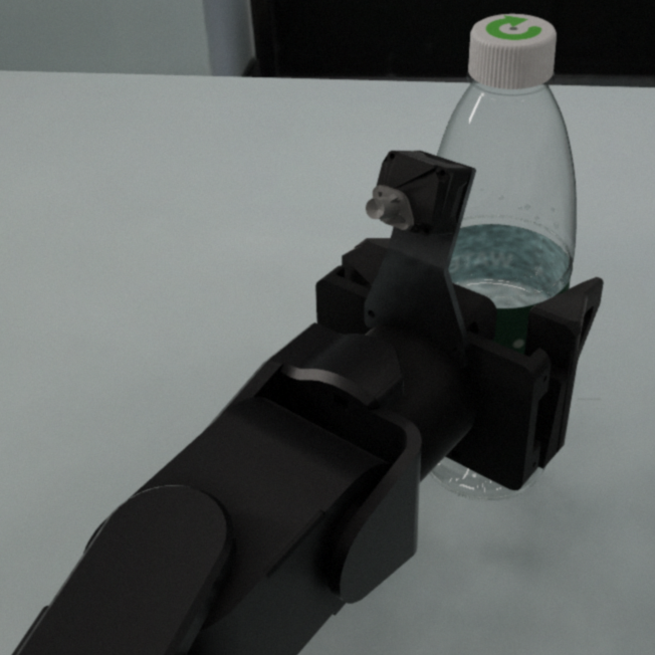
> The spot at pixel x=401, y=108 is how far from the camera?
86.3 cm or so.
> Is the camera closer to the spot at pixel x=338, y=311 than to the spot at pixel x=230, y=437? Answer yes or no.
no
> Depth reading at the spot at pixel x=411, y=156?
About 36.9 cm from the camera.
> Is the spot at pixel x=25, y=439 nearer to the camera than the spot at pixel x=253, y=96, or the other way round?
The spot at pixel x=25, y=439, I think.
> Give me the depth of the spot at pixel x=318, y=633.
Somewhere near 45.2 cm.
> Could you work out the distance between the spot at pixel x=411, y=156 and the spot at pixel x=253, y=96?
Estimated: 55.7 cm.
